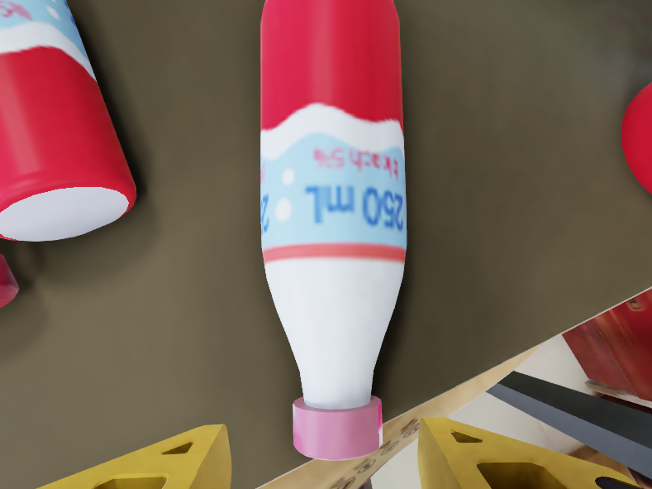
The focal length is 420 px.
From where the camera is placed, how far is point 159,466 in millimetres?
69

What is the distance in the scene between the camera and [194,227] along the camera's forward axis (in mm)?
155

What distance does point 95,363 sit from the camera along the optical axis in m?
0.148

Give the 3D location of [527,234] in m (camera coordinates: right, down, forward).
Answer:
(0.072, -0.003, 0.151)

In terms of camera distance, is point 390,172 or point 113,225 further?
point 113,225

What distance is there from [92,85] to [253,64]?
0.056 meters

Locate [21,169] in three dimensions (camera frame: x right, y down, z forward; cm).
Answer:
(-8.2, -2.0, 11.6)

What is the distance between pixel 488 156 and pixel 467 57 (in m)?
0.039

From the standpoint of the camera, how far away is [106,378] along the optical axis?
147mm

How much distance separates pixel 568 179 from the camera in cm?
15.3

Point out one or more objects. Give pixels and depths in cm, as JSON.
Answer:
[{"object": "bleach bottle", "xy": [321, 274], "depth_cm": 11.2}]

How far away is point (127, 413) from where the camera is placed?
145 millimetres

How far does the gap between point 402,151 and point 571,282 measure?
0.077 metres

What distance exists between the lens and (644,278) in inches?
5.79

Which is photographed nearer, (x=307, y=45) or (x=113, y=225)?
(x=307, y=45)

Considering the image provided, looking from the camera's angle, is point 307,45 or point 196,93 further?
point 196,93

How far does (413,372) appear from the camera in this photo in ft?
0.473

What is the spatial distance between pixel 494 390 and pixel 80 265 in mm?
801
